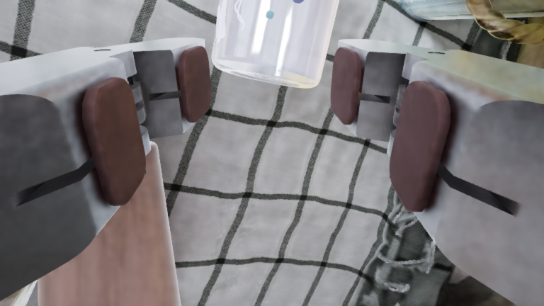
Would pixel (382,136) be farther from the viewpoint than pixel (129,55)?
Yes
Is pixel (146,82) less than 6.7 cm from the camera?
No
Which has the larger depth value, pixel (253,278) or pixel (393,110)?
Pixel (253,278)
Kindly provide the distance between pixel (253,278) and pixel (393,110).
20.9 cm
